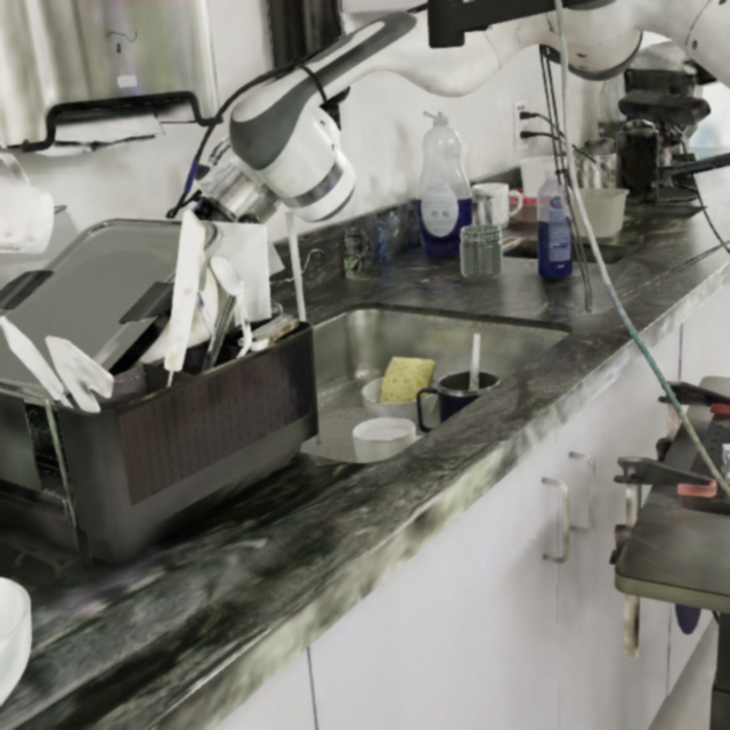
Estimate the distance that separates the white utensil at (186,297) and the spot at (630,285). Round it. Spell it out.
three feet
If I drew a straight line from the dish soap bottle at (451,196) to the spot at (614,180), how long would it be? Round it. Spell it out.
two feet
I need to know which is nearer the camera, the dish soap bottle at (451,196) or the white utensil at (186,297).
the white utensil
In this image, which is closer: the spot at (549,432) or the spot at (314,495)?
the spot at (314,495)
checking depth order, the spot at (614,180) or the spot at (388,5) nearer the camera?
the spot at (388,5)
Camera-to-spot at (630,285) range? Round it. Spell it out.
five feet
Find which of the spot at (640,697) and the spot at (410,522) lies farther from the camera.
the spot at (640,697)
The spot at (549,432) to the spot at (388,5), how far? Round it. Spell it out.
three feet
